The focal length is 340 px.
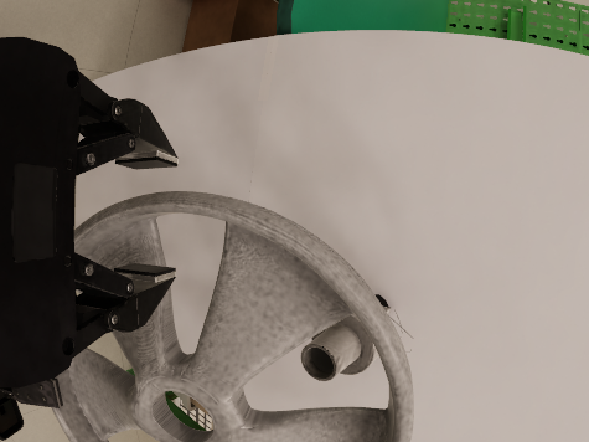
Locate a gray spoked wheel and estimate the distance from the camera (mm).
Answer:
(252, 297), 202 mm

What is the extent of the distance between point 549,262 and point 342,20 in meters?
0.463

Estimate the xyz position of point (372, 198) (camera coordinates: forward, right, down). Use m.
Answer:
(0.349, 0.083, -0.025)

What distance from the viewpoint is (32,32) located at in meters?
0.664

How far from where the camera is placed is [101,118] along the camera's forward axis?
0.339 ft

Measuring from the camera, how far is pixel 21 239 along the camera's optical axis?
52mm

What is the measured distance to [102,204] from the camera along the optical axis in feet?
2.553

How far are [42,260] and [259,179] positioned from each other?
15.06 inches

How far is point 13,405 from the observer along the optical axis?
26.1 cm

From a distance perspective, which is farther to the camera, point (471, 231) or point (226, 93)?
point (226, 93)

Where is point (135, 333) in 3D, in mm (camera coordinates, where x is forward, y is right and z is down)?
(200, -108, 74)

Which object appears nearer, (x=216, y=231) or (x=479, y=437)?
(x=479, y=437)

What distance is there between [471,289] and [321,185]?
0.659ft

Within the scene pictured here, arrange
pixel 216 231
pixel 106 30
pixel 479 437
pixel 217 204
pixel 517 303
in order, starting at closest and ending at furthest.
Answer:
pixel 217 204
pixel 517 303
pixel 479 437
pixel 216 231
pixel 106 30

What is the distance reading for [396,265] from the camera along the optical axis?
34.1cm

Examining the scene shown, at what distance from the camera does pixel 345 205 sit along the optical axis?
1.209 ft

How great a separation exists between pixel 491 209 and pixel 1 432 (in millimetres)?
589

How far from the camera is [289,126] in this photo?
1.315ft
